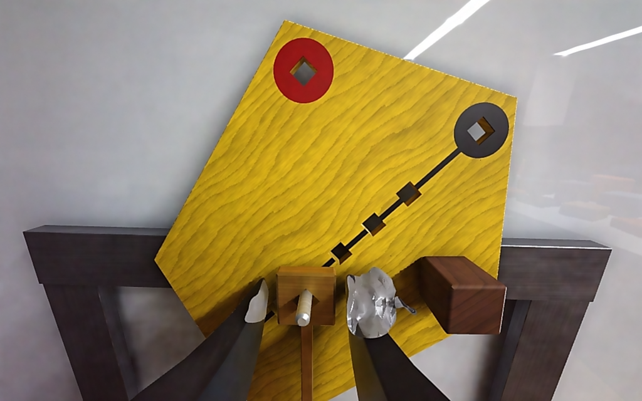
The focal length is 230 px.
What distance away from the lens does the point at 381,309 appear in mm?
82

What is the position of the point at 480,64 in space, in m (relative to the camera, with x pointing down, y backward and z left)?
(-0.061, -0.105, -0.072)

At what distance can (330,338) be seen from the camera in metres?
0.114

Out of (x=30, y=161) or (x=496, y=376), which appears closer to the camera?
(x=30, y=161)

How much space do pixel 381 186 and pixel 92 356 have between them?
194 millimetres

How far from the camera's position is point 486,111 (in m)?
0.094

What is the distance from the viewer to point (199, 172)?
0.121 meters

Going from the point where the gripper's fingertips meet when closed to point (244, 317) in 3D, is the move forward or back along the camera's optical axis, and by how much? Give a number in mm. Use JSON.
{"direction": "back", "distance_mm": 24}

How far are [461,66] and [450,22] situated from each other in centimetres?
1.8

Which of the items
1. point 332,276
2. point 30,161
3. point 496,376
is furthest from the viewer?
point 496,376

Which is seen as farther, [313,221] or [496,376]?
[496,376]

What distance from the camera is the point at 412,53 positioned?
10.5 cm

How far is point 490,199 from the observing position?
0.329 feet

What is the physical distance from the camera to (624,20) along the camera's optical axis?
100mm

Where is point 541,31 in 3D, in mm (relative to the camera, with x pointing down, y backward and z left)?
(-73, -101, -95)

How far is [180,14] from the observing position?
4.06 inches

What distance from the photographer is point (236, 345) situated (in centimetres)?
7.2

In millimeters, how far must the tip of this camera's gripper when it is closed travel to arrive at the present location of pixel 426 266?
52

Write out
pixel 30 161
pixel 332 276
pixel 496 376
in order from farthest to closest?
pixel 496 376 > pixel 30 161 > pixel 332 276

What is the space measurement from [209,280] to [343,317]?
0.066 metres

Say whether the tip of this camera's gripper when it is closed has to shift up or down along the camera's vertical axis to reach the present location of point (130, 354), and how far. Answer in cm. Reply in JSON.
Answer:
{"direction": "down", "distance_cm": 6.1}

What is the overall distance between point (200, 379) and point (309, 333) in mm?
48

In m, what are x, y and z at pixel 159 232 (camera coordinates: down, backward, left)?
(0.016, -0.120, 0.083)

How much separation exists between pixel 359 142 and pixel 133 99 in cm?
11.0

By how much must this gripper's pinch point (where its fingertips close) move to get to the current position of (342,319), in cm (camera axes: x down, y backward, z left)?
(1.7, -0.7, -1.6)

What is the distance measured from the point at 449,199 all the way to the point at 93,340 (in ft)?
0.682

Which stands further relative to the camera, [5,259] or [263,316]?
[5,259]
